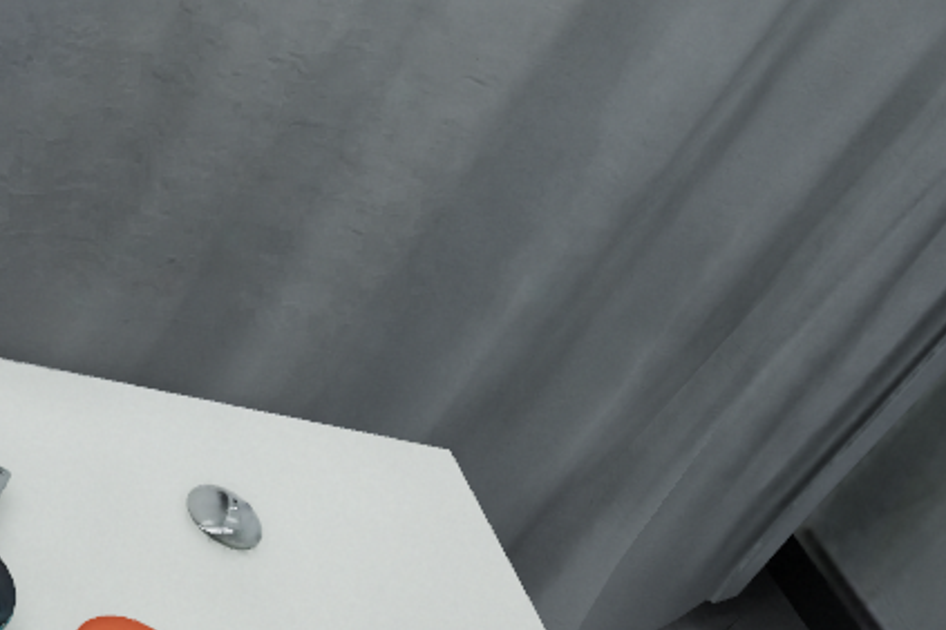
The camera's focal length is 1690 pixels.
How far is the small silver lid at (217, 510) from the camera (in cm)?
147.1
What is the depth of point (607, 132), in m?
2.170
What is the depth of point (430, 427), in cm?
244.6
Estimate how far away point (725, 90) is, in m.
2.217
